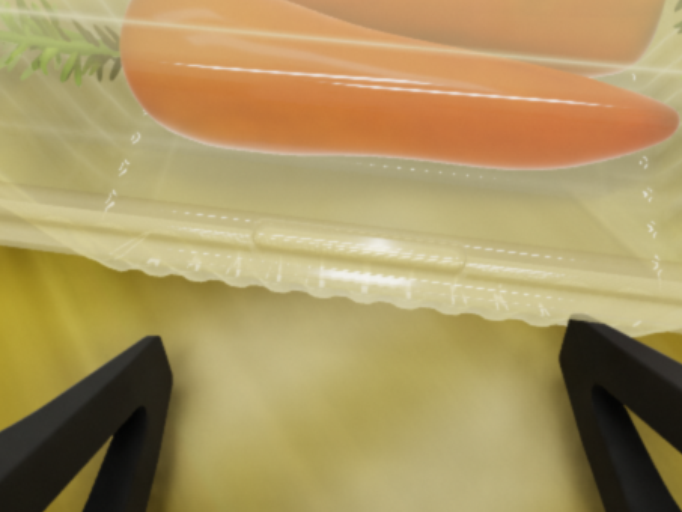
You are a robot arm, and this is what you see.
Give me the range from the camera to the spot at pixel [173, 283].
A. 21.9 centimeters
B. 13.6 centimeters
B
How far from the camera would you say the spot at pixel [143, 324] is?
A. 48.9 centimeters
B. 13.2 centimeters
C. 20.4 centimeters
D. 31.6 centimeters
B
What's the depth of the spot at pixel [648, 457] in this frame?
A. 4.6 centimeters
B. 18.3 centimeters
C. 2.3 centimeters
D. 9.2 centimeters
D
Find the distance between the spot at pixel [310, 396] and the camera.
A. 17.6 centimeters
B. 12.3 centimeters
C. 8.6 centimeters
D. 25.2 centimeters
B
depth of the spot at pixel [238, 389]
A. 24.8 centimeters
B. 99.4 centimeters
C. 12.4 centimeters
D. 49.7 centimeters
C
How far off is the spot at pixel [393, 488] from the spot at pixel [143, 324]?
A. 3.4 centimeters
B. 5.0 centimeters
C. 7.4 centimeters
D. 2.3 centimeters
C
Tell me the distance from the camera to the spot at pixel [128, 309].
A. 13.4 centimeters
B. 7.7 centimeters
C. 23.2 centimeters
A
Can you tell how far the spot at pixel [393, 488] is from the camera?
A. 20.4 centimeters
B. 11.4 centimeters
B
